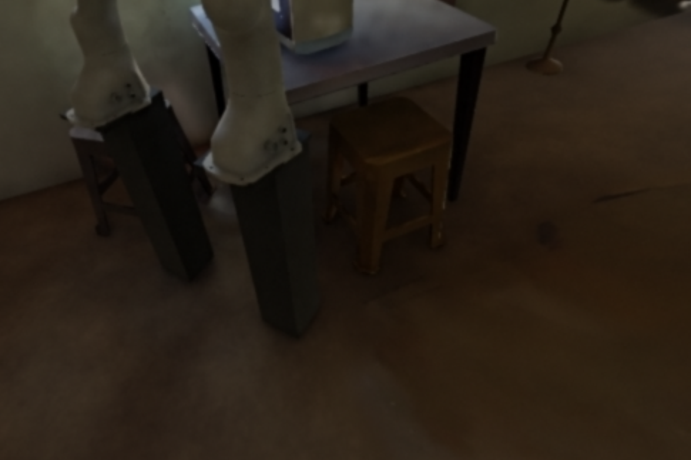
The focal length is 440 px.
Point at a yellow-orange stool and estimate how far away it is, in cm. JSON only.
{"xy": [376, 134], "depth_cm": 136.6}
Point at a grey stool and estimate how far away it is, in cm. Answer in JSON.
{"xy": [83, 140], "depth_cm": 150.8}
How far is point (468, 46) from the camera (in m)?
1.278
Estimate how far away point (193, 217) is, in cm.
148.4
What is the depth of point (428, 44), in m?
1.254
